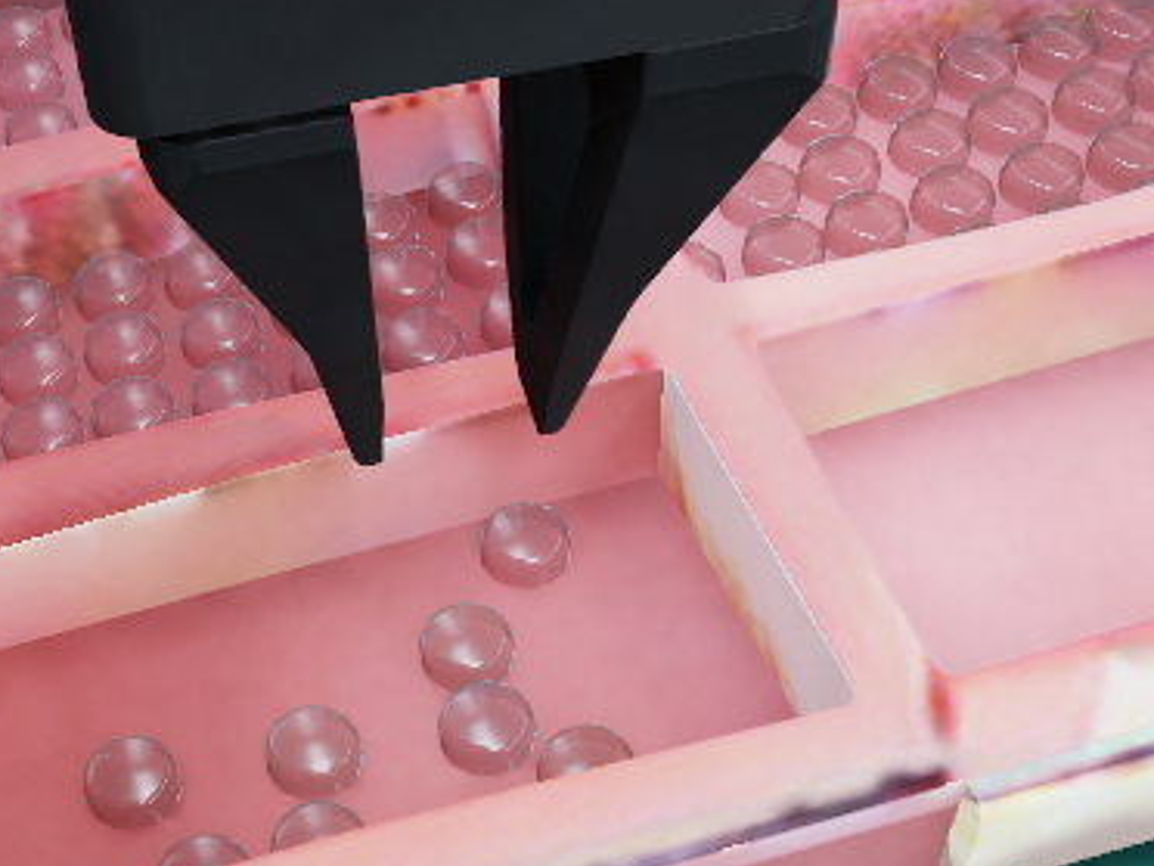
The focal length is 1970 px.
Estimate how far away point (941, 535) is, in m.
0.305
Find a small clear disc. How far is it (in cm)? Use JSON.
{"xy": [128, 774], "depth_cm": 28.4}
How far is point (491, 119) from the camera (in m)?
0.349
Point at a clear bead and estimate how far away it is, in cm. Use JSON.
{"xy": [454, 662], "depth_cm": 29.2}
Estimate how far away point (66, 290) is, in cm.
35.2
